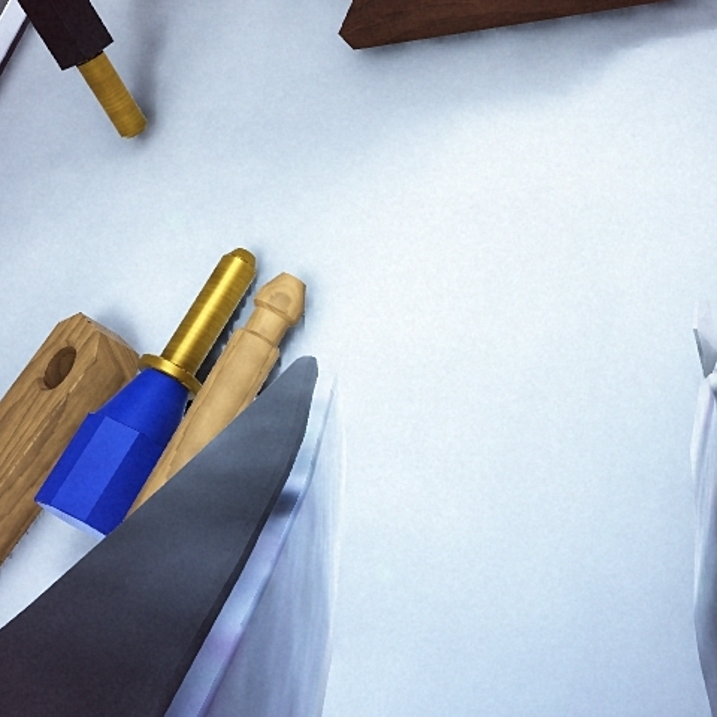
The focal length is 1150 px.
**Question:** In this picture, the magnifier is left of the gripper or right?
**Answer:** Left

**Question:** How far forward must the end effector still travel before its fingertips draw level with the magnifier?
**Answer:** Approx. 21.1 centimetres

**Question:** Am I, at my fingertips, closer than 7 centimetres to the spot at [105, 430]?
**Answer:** No

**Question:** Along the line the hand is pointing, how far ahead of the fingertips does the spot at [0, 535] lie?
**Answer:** Approx. 11.2 centimetres

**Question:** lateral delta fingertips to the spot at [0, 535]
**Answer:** Left 10.3 centimetres

